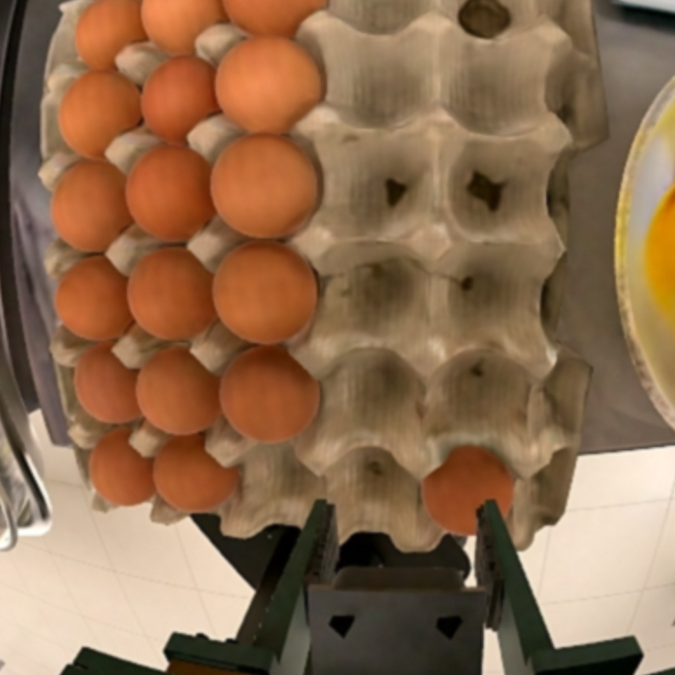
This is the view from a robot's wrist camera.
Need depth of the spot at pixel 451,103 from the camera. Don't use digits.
One hundred eighty-nine millimetres

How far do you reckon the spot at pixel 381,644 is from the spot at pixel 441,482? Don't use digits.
One hundred forty-two millimetres

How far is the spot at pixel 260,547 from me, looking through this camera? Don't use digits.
Eight hundred sixty-five millimetres

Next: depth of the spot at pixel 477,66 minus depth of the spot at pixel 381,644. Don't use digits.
One hundred twenty-six millimetres

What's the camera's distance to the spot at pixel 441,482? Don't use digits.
One hundred ninety-four millimetres

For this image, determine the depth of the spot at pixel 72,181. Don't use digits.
One hundred eighty-seven millimetres

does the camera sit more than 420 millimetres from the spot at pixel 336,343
No

